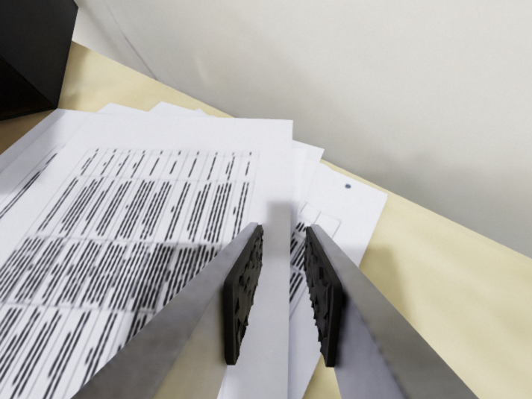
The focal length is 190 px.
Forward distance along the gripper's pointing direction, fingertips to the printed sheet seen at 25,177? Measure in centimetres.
~8.0 centimeters
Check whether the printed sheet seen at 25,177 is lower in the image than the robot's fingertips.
no
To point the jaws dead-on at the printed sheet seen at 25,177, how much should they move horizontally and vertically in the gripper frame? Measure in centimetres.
22.7 centimeters to the left, 3.4 centimeters up
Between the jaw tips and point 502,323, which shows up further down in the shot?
point 502,323
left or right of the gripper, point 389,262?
right
